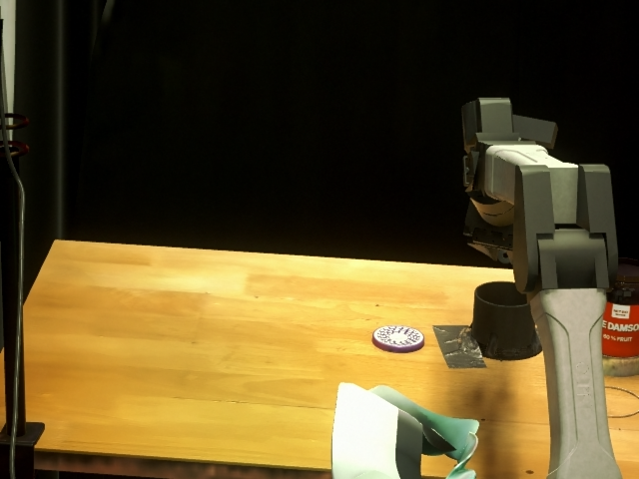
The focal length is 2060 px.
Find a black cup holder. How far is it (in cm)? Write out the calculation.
Location: (511, 333)
Edges: (474, 292), (494, 359)
Size in the image = √((494 − 474)² + (359 − 292)²) = 70 px
Actual size ≈ 8.7 cm
Depth = focal length × actual size ÷ size in the image = 2060 × 8.7 ÷ 70 = 256.0 cm
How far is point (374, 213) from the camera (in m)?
3.071
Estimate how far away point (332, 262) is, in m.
2.811
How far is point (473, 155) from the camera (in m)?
2.231
